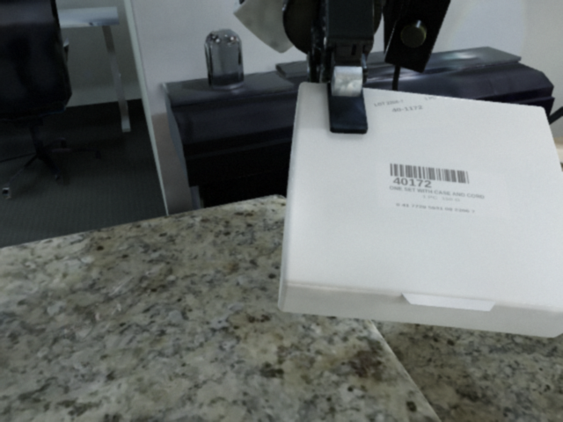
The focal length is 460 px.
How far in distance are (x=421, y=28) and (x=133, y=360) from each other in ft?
1.115

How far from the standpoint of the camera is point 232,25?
1.668 meters

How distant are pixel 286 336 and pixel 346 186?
0.146 meters

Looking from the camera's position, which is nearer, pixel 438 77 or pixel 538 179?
pixel 538 179

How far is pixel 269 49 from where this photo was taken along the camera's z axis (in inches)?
69.23

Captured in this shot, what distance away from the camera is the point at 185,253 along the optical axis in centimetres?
42.3

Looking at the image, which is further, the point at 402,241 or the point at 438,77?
the point at 438,77

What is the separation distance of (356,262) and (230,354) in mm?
149

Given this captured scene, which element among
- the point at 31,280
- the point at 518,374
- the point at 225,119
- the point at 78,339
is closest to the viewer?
the point at 78,339

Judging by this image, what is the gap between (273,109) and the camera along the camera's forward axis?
1.483 m

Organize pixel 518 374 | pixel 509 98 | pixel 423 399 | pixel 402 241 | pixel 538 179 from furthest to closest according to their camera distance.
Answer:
pixel 509 98 → pixel 518 374 → pixel 423 399 → pixel 538 179 → pixel 402 241

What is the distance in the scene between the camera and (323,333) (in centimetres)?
33.6

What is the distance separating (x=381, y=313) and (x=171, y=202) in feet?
5.859

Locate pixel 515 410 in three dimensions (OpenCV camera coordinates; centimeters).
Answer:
(21.0, 17.9, 40.8)

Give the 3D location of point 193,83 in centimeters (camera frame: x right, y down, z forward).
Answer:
(-31.1, -45.1, 161.6)

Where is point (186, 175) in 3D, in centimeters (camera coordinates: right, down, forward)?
(-29.9, -11.2, 142.6)

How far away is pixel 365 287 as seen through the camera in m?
0.209

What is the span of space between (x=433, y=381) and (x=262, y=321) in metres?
0.198

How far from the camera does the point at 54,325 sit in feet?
1.143

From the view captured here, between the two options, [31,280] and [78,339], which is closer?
[78,339]

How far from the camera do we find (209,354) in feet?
1.056

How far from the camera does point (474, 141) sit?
25.9 centimetres

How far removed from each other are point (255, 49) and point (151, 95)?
1.406 ft
